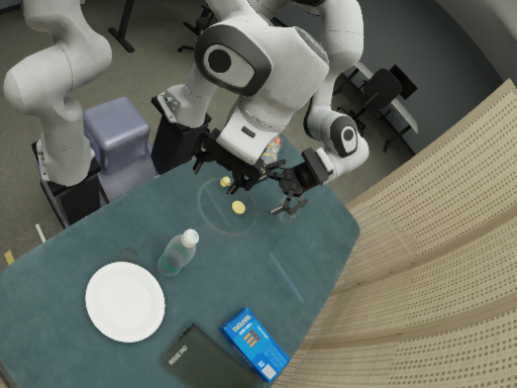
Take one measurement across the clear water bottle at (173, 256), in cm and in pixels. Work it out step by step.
Physical size: about 5.5 cm
Edge pixels: (165, 249), (185, 265)
Size in the image = sqrt((185 - 165)^2 + (265 - 249)^2) = 26 px
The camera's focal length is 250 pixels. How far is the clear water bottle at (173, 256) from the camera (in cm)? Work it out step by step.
Distance from the camera = focal length * physical size / size in the image = 250 * 5.5 / 26 = 52.9 cm
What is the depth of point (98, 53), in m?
0.361
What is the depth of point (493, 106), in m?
0.607
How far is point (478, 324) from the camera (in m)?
0.462
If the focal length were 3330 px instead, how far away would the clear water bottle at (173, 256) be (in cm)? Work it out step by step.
Distance from the camera = focal length * physical size / size in the image = 3330 * 5.5 / 26 = 704.4 cm
